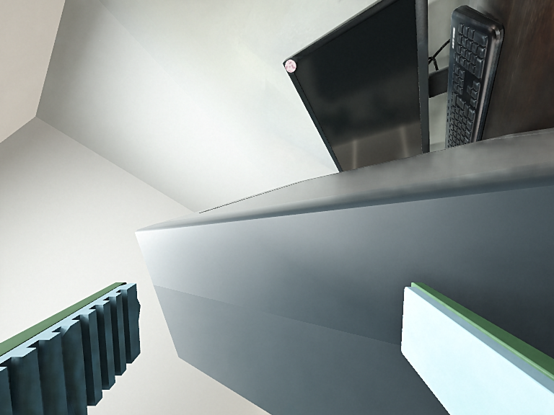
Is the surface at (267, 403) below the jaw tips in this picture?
yes
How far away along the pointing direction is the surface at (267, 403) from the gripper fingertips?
8.5 cm
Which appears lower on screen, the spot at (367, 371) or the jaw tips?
the spot at (367, 371)
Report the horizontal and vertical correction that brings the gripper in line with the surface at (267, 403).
0.5 cm to the left, 13.1 cm down
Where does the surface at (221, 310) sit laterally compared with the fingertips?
4.4 cm to the left
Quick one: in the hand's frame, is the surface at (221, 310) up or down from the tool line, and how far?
5.8 cm down
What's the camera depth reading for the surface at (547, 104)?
23.8 cm
